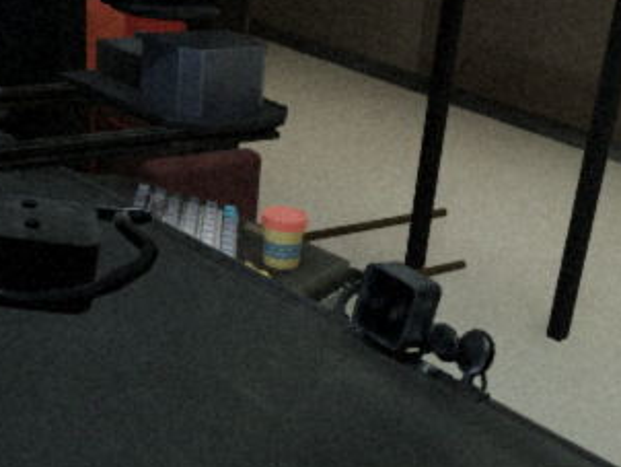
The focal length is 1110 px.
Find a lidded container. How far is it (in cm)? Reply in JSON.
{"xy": [286, 241], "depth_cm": 110.1}
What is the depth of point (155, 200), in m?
1.175
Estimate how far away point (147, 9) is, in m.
1.013
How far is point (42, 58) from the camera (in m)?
1.180
